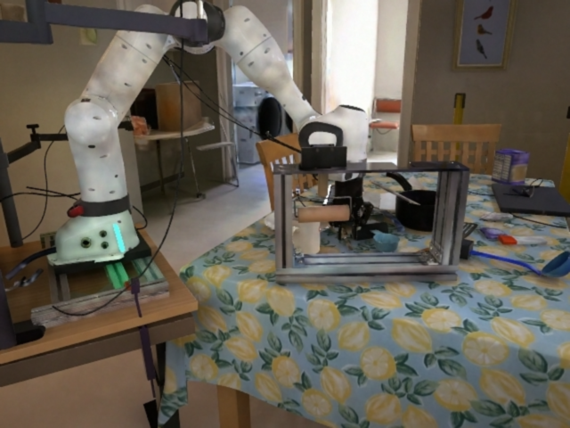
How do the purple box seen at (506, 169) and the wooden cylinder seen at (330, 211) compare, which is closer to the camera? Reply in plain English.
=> The wooden cylinder, I think.
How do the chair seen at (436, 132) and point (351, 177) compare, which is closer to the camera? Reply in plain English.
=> Point (351, 177), I think.
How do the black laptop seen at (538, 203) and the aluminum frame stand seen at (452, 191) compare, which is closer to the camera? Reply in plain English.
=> The aluminum frame stand, I think.
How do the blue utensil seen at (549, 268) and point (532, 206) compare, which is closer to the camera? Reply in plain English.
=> The blue utensil seen at (549, 268), I think.
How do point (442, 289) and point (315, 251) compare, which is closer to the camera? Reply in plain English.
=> Point (442, 289), I think.
